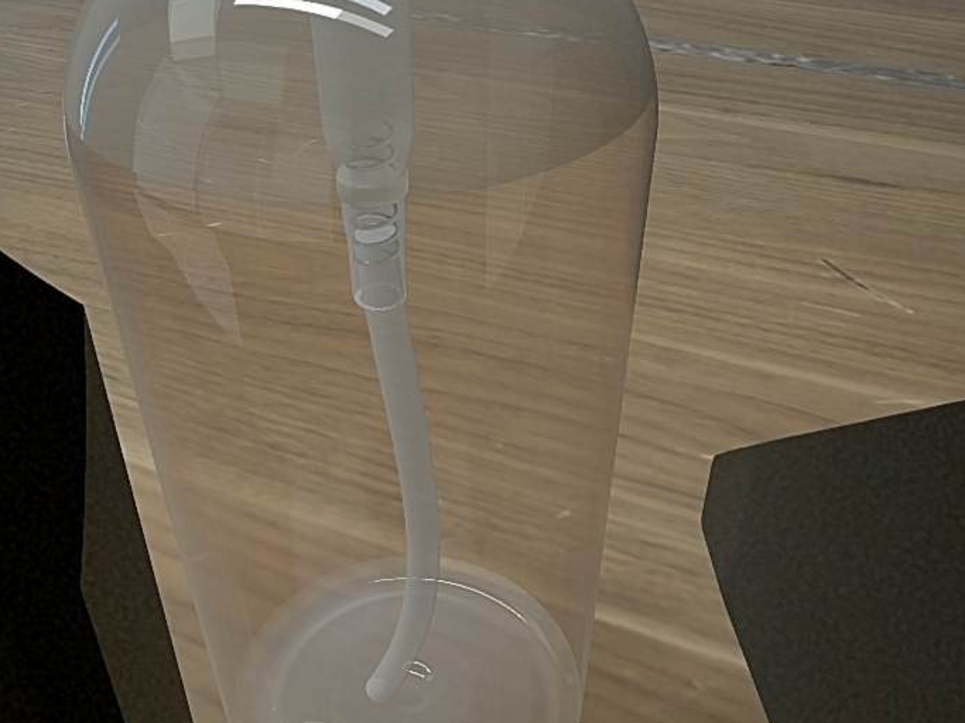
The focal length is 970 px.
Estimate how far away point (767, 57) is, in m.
0.478
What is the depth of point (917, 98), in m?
0.438
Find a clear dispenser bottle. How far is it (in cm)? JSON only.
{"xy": [324, 213], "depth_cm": 8.9}
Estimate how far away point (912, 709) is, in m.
0.072
